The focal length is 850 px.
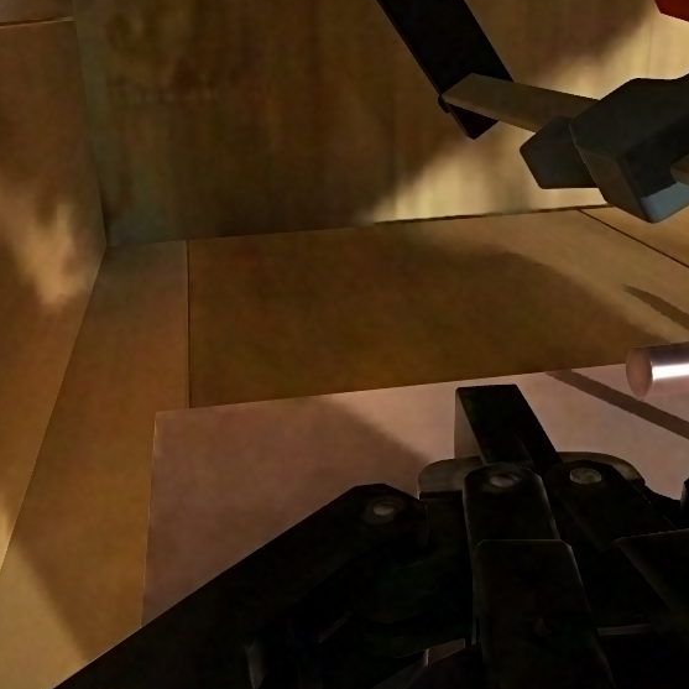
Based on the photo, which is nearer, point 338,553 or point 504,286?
point 338,553

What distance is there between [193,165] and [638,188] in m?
0.820

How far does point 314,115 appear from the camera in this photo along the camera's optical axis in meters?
0.958

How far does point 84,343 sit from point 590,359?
0.354 meters

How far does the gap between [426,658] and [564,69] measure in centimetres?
96.8

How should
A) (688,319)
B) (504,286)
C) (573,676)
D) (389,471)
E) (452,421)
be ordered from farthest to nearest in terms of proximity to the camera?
(504,286), (688,319), (452,421), (389,471), (573,676)

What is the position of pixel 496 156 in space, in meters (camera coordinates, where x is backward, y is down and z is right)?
(-1.012, -0.223, 0.180)

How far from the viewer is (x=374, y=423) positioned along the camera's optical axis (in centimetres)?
22.9

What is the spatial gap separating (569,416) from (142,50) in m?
0.799

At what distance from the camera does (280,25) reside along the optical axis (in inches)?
36.10

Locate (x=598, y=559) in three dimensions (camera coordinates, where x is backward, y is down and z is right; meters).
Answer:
(-0.109, 0.027, 0.032)

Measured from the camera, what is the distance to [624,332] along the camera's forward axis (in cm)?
60.1

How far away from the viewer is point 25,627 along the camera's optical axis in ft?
1.092

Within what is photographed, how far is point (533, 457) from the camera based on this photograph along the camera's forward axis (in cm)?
13.8

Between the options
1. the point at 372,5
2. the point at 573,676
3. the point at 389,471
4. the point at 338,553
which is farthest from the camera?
the point at 372,5

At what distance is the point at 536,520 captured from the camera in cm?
11.4

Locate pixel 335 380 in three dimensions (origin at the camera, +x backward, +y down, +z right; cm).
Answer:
(-54.1, 2.3, -0.6)

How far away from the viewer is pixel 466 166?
1.010 metres

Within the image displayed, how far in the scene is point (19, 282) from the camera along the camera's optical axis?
0.454m

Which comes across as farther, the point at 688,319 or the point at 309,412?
the point at 688,319

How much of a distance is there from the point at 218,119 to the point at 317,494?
31.80 inches

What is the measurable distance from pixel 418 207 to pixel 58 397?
0.590m
